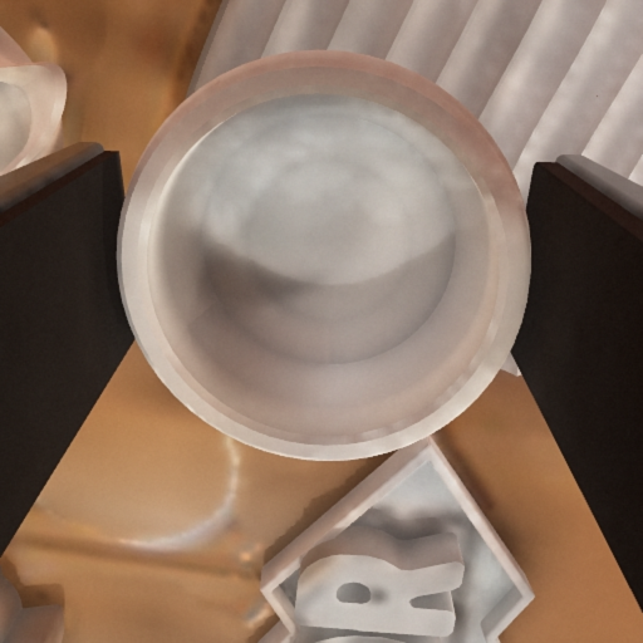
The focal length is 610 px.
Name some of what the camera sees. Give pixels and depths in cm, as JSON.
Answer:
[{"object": "small round white pot", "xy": [299, 201], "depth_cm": 10.4}]

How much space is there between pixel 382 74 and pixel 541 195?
2.7 centimetres

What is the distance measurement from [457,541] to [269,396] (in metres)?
0.10

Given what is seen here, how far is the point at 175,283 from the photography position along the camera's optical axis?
9.5 cm

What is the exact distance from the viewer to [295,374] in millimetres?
104

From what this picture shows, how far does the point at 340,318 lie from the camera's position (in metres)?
0.11

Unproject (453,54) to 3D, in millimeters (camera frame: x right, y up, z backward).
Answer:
(29, 59, -135)

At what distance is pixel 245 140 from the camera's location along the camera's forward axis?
9.6 cm

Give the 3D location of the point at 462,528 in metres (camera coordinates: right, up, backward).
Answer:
(0.040, -0.059, -0.174)

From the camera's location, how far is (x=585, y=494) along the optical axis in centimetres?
6.5

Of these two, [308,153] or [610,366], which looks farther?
[308,153]

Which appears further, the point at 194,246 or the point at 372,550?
the point at 372,550

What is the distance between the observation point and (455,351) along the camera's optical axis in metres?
0.09

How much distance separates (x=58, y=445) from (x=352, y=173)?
0.06 metres

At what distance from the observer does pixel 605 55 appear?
0.14m

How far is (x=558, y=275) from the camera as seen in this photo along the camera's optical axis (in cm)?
7.5

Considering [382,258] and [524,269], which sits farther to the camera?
[382,258]
